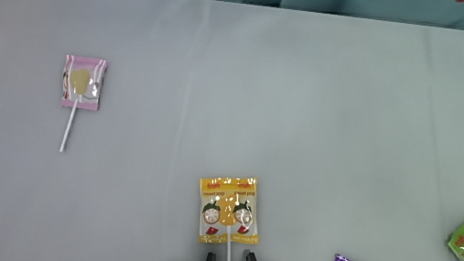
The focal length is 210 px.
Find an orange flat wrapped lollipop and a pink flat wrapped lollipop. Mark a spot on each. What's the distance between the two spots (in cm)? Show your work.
Orange flat wrapped lollipop: at (228, 202), depth ≈ 20.8 cm
Pink flat wrapped lollipop: at (83, 83), depth ≈ 23.6 cm
Gap in the image plane ≈ 20.1 cm
Depth gap = 23.6 - 20.8 = 2.8 cm
Total distance = √(gap in the image plane² + depth gap²) = √(20.1² + 2.8²) = 20.3 cm
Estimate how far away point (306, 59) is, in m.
0.250
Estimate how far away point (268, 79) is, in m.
0.244
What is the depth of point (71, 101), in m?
0.234
